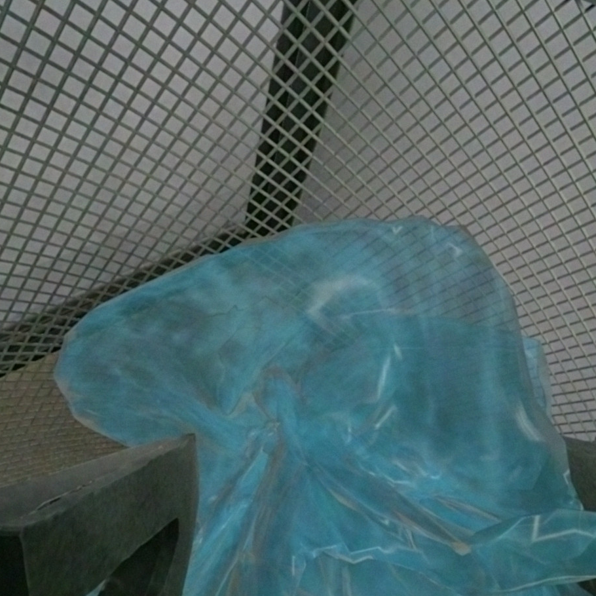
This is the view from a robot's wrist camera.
Q1. Range to the spot at pixel column 570, row 330 in m? Leave out the unit.
A1. 0.10

Q2. Looking at this photo, what's the depth of the spot at pixel column 60, row 339 in m? Leave out the unit.
A2. 0.31

Q3. Need depth of the spot at pixel column 592, row 405 from the camera. (Unit: m) Leave out the unit.
A3. 0.26

Q4. which is nearer, the spot at pixel column 462, row 32 or the spot at pixel column 405, row 137
A4. spot at pixel column 462, row 32

Q5. Compute the depth of the spot at pixel column 234, row 40 in camera coordinates. (Unit: m) Leave out the unit.
A5. 0.07

